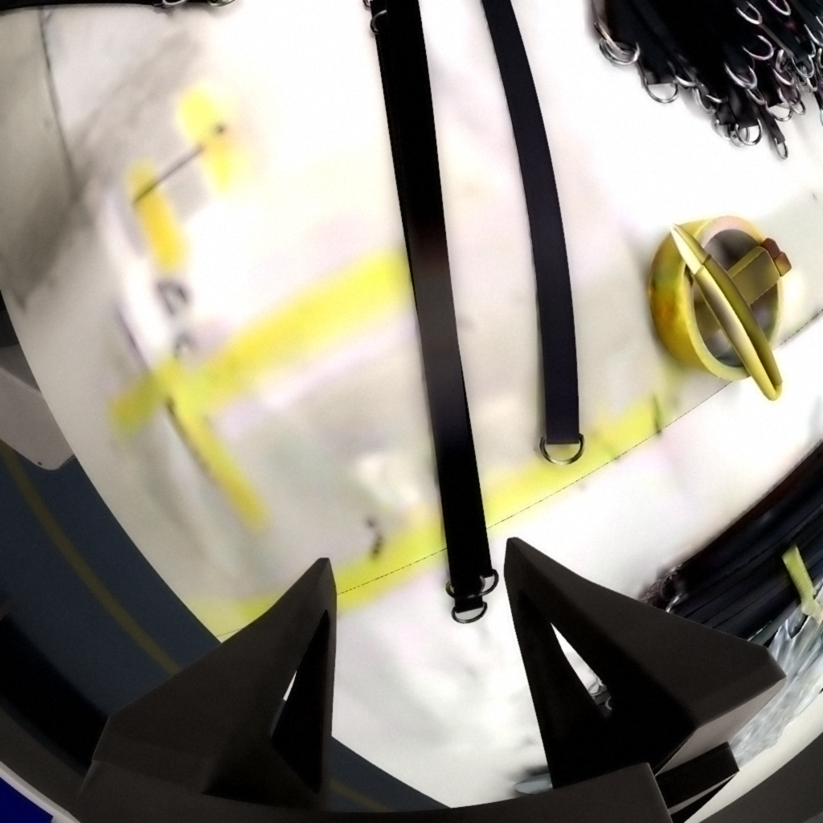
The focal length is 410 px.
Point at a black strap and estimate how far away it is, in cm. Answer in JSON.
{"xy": [431, 223], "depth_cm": 17.3}
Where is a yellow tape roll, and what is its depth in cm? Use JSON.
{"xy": [668, 327], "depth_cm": 18.4}
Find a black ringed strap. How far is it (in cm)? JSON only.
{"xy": [563, 358], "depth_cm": 19.2}
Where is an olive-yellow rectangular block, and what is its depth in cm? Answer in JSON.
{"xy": [751, 277], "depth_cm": 16.0}
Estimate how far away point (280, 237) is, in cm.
17.8
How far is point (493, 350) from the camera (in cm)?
19.8
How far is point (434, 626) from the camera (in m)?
0.24
